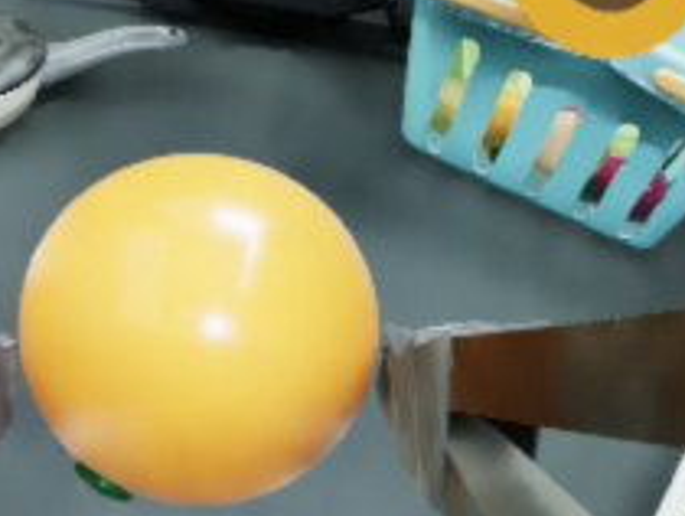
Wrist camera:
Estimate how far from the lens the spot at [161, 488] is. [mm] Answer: 88 mm
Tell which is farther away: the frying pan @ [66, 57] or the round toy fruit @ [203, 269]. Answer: The frying pan
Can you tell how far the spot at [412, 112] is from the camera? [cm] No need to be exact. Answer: 39 cm
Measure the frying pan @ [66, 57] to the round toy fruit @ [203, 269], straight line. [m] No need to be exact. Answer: 0.32 m
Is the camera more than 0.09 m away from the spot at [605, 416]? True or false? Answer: False
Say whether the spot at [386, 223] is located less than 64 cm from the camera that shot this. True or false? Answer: True
